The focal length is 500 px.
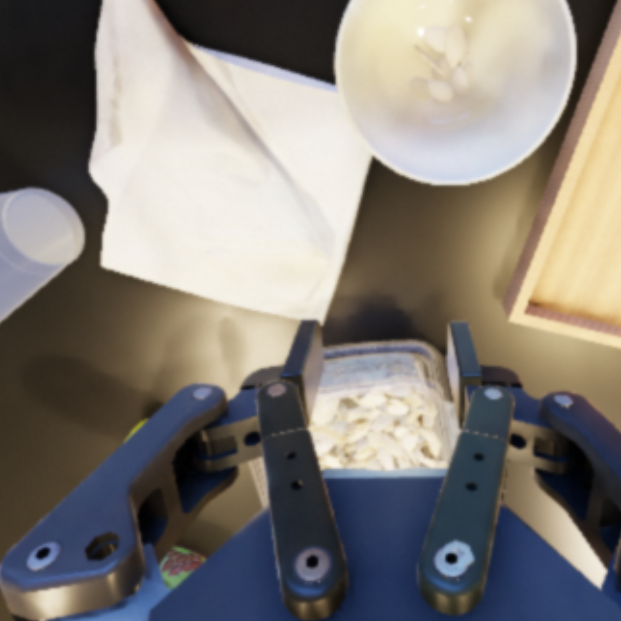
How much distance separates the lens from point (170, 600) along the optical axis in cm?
10.0

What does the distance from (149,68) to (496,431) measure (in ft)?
0.958

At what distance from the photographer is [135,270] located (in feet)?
1.249

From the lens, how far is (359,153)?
31.0 cm

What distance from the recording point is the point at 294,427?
5.24 inches

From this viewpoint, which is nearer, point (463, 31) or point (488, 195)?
point (463, 31)

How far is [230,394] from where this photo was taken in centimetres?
42.5

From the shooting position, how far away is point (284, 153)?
31.9 centimetres

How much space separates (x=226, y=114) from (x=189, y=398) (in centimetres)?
22.4

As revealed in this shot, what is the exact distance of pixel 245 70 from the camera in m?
0.300

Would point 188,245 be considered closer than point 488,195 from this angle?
No

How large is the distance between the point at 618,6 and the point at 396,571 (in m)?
0.307

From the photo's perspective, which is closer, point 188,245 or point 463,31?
point 463,31

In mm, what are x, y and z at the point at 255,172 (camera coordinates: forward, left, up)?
(326, 33, 93)

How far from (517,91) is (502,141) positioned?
0.104 ft

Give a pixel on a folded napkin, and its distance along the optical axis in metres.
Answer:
(234, 193), 0.336 metres

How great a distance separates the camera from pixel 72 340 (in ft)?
1.394

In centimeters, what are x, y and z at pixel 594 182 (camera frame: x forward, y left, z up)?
(28.7, -18.2, 8.3)
